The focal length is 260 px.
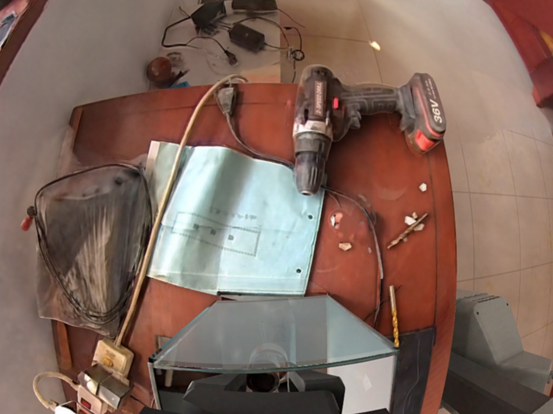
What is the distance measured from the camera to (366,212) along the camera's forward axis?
1.065 ft

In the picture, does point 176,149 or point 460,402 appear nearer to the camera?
point 176,149

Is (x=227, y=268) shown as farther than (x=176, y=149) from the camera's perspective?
No

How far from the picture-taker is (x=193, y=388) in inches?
3.85

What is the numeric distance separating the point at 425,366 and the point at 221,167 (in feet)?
1.388

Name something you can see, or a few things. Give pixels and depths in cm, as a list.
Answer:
- beige electrical box [106, 354]: 27.3 cm
- cordless drill [321, 102]: 31.0 cm
- light blue paper sheet [207, 224]: 32.8 cm
- cord [228, 95]: 35.5 cm
- plastic bag [94, 256]: 29.0 cm

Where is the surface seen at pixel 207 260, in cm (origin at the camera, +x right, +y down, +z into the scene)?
(-9.0, 7.0, 32.5)

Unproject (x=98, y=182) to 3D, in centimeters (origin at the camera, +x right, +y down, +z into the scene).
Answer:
(-24.3, -3.5, 29.8)

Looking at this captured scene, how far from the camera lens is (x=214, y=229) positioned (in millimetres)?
332

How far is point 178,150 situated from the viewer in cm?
33.8

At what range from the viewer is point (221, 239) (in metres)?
0.330

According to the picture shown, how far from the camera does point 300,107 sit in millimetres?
319

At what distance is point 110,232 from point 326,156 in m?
0.296

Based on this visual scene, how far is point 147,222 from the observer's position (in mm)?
321

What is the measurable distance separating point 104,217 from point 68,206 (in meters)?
0.054

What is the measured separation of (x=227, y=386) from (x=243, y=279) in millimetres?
219

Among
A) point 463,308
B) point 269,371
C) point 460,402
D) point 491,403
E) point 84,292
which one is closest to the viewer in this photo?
point 269,371

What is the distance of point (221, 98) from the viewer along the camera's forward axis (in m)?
0.355
